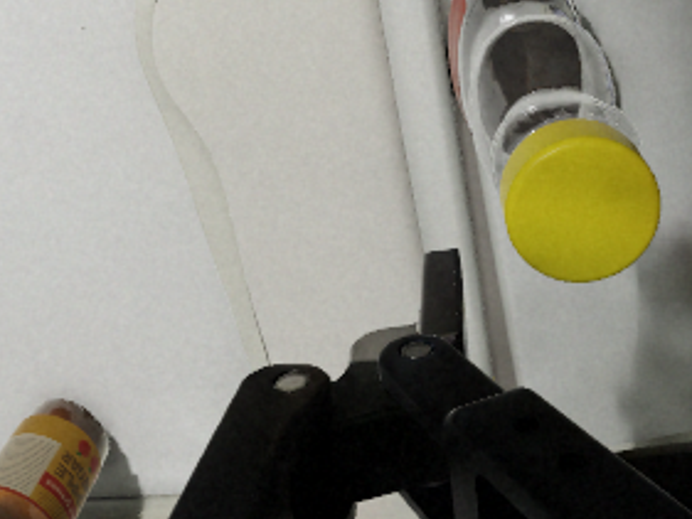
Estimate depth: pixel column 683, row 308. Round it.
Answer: 0.46 m
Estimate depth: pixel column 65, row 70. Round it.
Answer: 0.44 m
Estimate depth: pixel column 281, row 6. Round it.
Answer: 0.40 m
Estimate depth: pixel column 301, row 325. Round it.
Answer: 0.48 m
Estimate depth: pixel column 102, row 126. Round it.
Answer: 0.45 m
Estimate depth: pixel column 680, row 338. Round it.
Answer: 0.47 m
